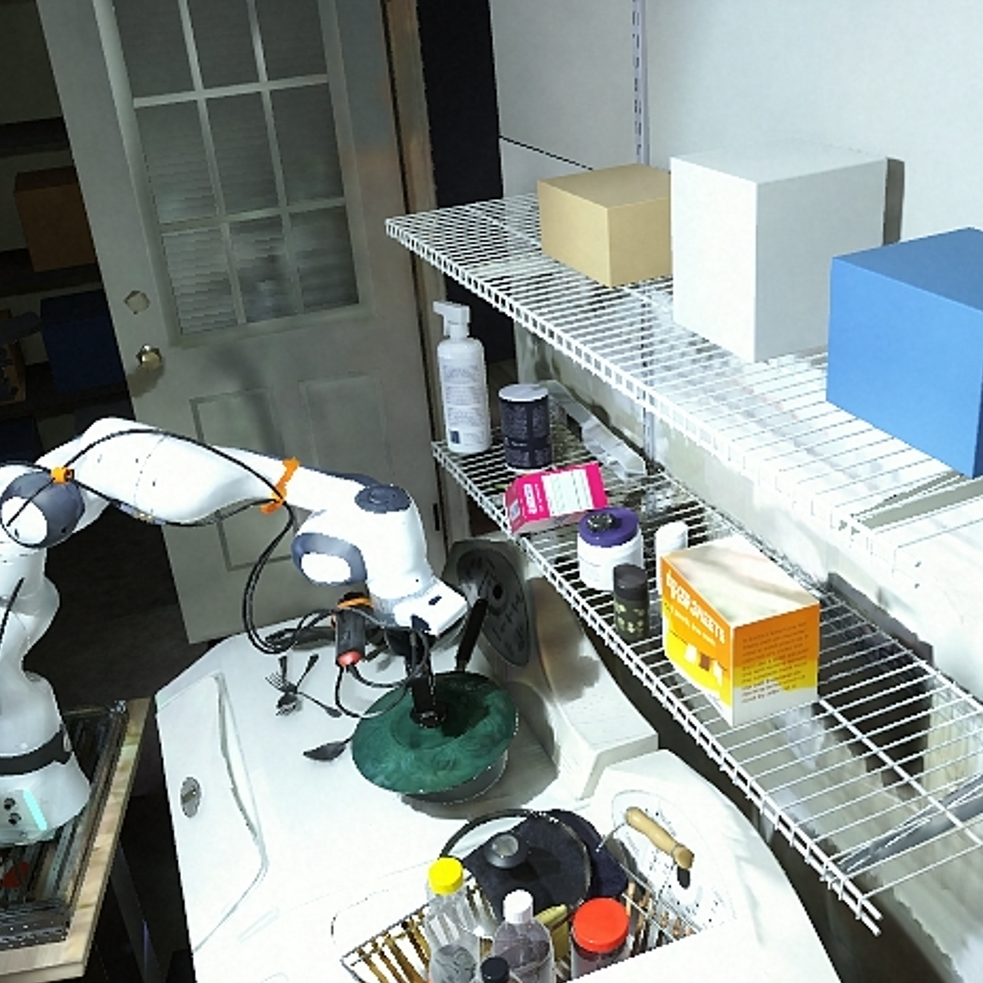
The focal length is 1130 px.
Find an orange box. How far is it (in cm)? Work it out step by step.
Position in the image: (752, 648)
Opposite edges: (719, 539), (764, 717)
Size in pixels = √((764 - 719)² + (717 - 539)²) = 184 px
Real size ≈ 22.2 cm
Distance from the camera = focal length × real size / size in pixels = 1130 × 22.2 / 184 = 136.3 cm
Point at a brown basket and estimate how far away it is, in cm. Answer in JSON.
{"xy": [412, 930], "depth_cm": 133.5}
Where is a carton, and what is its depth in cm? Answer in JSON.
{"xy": [591, 223], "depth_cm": 152.9}
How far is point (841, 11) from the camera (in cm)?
126.8
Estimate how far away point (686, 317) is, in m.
1.351
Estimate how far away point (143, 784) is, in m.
3.078
